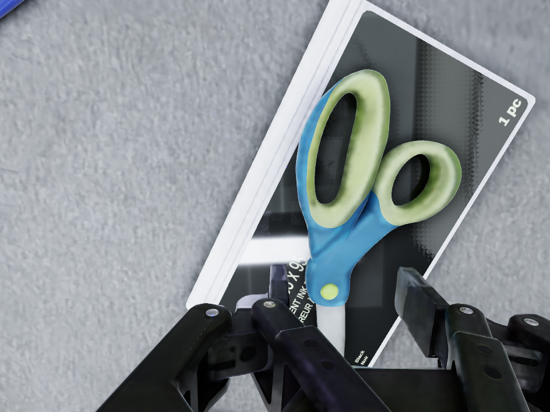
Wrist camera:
From the viewpoint of this shot, is pixel (465, 305) under 3 inches away? -> no
distance from camera to pixel (84, 270)? -> 8.7 inches
quick check: pixel (433, 5) or pixel (187, 384) closer to cam? -> pixel (187, 384)
What's the z-distance of pixel (50, 128) from the camera? -> 8.0 inches
